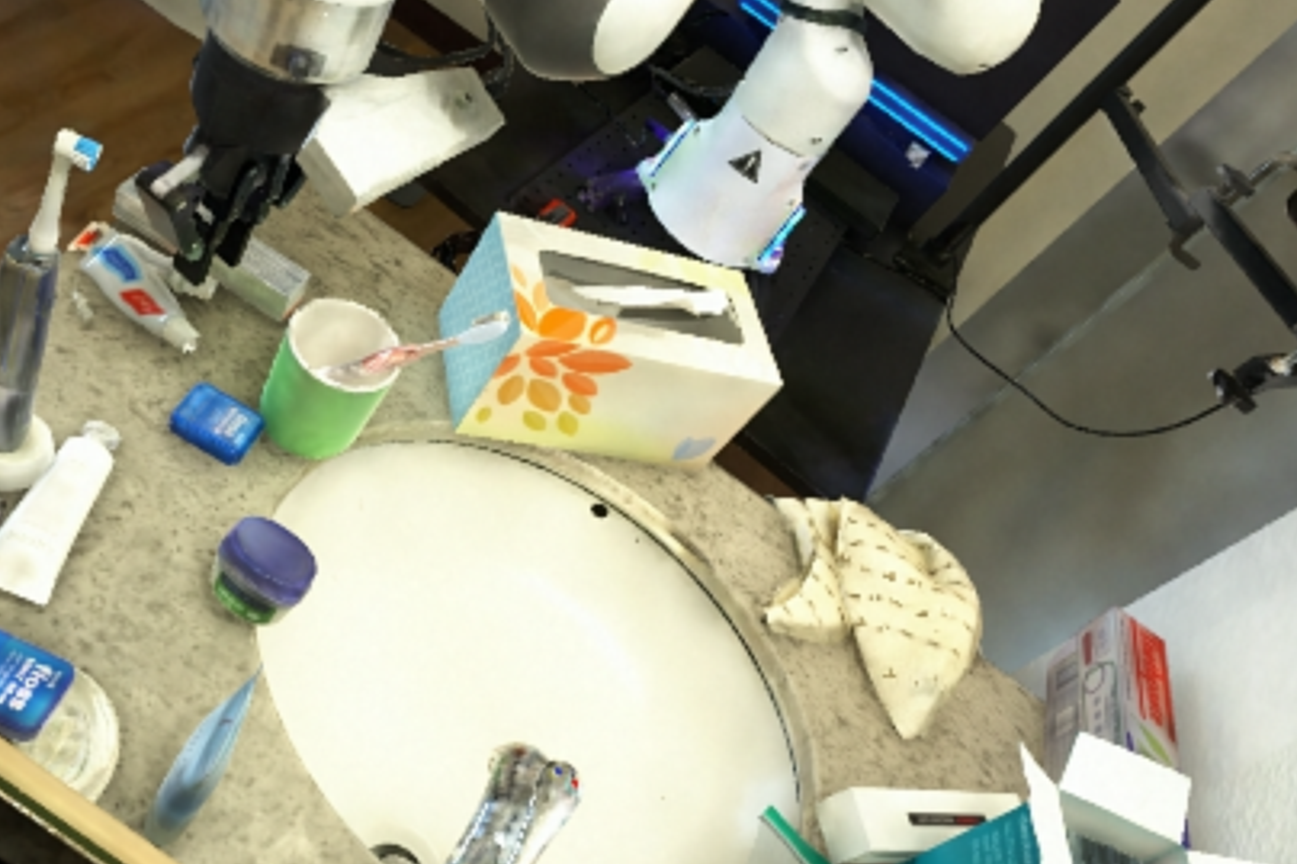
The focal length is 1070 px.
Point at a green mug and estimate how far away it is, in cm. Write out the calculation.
Location: (309, 403)
Edge pixels: (279, 443), (368, 309)
Size in pixels = sqrt((368 - 279)**2 + (443 - 309)**2) = 161 px
True size ~ 10.6 cm
Distance from the camera = focal length * true size / size in pixels = 1070 * 10.6 / 161 = 70.4 cm
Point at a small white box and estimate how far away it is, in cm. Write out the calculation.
Location: (845, 823)
Edge pixels: (918, 790), (918, 854)
Size in pixels = 854 - 790 = 64 px
True size ~ 4.2 cm
Distance from the camera = focal length * true size / size in pixels = 1070 * 4.2 / 64 = 70.2 cm
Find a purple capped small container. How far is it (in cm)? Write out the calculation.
Location: (245, 570)
Edge pixels: (225, 606), (295, 536)
Size in pixels = sqrt((295 - 225)**2 + (606 - 536)**2) = 99 px
True size ~ 5.9 cm
Distance from the camera = focal length * true size / size in pixels = 1070 * 5.9 / 99 = 63.8 cm
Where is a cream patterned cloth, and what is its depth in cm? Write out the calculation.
Location: (894, 582)
Edge pixels: (786, 529), (963, 677)
Size in pixels = sqrt((963 - 786)**2 + (677 - 529)**2) = 231 px
True size ~ 17.4 cm
Distance from the camera = focal length * true size / size in pixels = 1070 * 17.4 / 231 = 80.6 cm
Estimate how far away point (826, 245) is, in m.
1.32
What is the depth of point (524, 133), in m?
1.19
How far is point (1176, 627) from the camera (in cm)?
94.6
